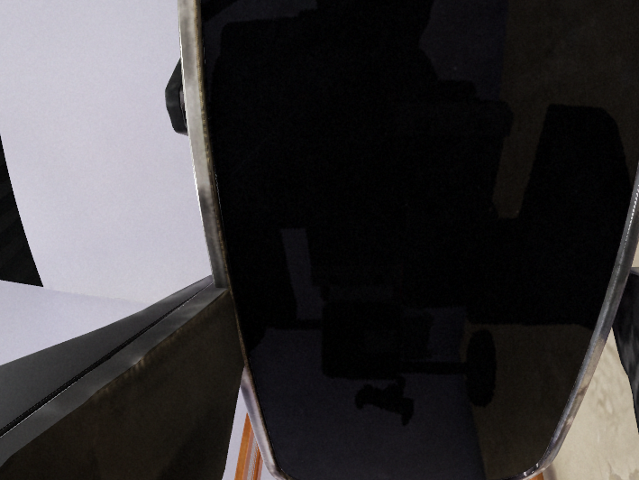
[INFO] depth at the black phone seen at 470,84 (centimeters): 5.5
[INFO] camera depth of the point at 103,244 (centimeters): 83.5
[INFO] 3D dist the point at 251,180 to the black phone seen at 470,84 (centimeters): 3.5
[INFO] depth of the point at 247,6 (centimeters): 5.3
[INFO] distance from the point at 247,6 to the point at 193,293 (centimeters): 4.6
[INFO] line length the point at 534,209 to the point at 103,244 (centimeters): 91.5
[INFO] Distance (the point at 429,240, the point at 595,263) (centimeters): 3.1
